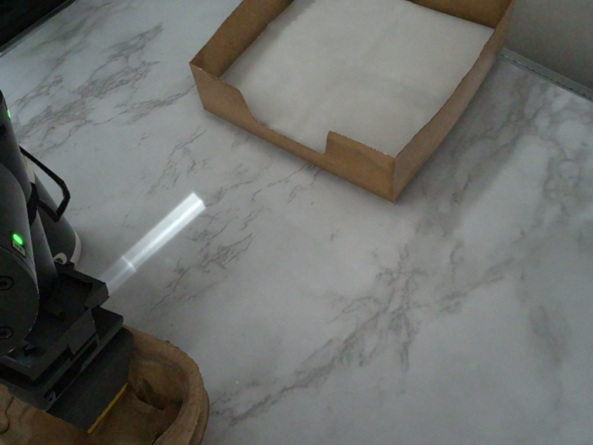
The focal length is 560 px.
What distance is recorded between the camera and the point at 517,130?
0.486m

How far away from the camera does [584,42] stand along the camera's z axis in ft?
1.726

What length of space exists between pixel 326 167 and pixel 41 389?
0.948 ft

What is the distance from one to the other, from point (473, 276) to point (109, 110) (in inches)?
14.74

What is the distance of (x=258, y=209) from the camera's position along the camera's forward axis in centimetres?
47.8

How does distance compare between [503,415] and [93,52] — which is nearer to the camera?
[503,415]

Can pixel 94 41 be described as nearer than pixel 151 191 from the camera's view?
No

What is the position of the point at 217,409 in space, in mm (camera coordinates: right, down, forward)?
(-56, 132, 400)

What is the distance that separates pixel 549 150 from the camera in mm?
472

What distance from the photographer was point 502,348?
39.7cm

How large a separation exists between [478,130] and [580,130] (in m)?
0.083

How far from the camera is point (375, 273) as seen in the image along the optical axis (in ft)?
1.433

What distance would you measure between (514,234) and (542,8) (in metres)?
0.239

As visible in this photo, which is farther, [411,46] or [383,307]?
[411,46]

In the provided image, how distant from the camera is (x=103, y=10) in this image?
632 millimetres

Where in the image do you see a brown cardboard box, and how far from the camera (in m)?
(353, 166), 0.456 m

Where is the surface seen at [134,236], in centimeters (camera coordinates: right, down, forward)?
(-13.7, 1.1, 48.0)

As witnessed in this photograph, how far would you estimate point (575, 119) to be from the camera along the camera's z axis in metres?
0.484
